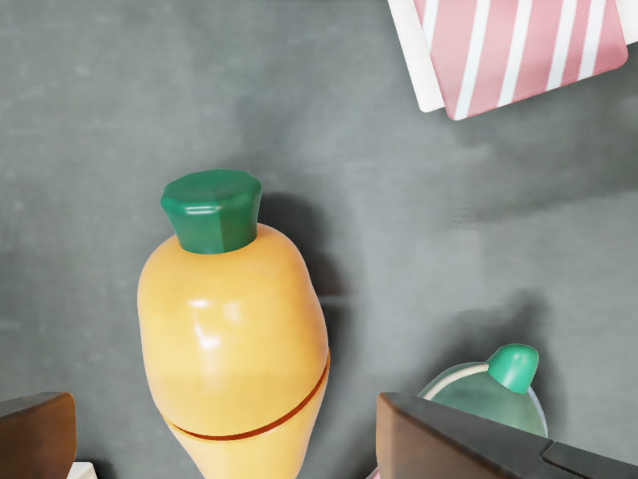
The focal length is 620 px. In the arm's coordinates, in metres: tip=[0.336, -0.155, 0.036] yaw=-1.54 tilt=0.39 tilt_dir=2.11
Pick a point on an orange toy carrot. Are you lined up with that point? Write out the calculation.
Orange toy carrot: pixel (209, 363)
Spot straight below the gripper: (280, 361)
Error right in the image ≈ -0.011 m
Error up in the image ≈ 0.001 m
Image right, in the arm's axes = (cos(yaw), sin(yaw)) = (cos(-1.54), sin(-1.54)) = (0.031, -1.000)
Image up, in the arm's axes = (-sin(yaw), cos(yaw)) = (1.000, 0.031)
Move = error right × image right + error up × image up = -0.011 × (0.031, -1.000) + 0.001 × (1.000, 0.031) = (0.001, 0.011) m
Goal = tip + move = (0.336, -0.155) + (0.001, 0.011) = (0.337, -0.144) m
Length of the move = √(0.001² + 0.011²) = 0.011 m
Lined up (within 0.02 m)? 0.011 < 0.02, so yes
